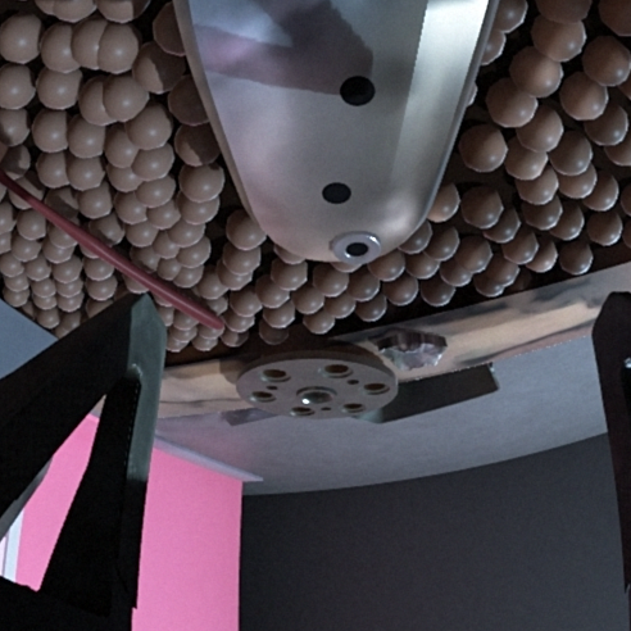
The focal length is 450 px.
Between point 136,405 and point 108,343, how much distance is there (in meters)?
0.02

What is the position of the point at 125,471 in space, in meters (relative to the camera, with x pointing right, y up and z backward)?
(-0.035, -0.029, -0.076)

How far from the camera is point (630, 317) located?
72 millimetres

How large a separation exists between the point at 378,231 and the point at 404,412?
115.4cm

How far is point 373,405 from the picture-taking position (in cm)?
34.7

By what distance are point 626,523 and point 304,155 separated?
12.1 centimetres

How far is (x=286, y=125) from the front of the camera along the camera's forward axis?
4.42 inches

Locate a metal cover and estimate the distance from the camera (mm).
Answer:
[332, 58], 95 mm

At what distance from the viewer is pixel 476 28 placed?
8.8 centimetres

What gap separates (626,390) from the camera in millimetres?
74

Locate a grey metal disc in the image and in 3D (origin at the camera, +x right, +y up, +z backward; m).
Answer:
(314, 380), at (-0.001, -0.044, -0.304)

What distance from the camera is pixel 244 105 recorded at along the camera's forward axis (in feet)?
0.36

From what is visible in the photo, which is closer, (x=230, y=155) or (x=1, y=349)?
(x=230, y=155)

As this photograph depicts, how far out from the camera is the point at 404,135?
0.375 feet

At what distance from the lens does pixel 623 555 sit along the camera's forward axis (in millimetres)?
69

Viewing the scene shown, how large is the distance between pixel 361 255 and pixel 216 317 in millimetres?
124

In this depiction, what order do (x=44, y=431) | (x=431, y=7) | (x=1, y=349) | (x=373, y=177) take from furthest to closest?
(x=1, y=349)
(x=373, y=177)
(x=431, y=7)
(x=44, y=431)

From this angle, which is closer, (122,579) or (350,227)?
(122,579)

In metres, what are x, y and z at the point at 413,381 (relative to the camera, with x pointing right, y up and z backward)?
(0.273, -0.190, -1.250)
